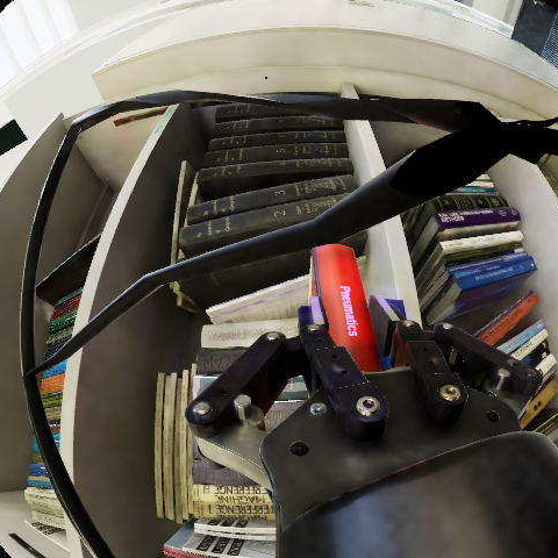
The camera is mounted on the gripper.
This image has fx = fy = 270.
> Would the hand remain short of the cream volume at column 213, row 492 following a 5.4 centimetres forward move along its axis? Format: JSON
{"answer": false}
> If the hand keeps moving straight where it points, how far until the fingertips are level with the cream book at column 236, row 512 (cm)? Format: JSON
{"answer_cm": 1.1}
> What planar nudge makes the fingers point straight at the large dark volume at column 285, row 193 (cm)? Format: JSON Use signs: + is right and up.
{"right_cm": -4.0, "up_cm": 6.7}
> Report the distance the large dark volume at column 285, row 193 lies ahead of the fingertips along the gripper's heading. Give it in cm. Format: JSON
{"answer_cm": 28.7}
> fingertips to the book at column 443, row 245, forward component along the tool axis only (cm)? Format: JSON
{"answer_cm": 27.5}
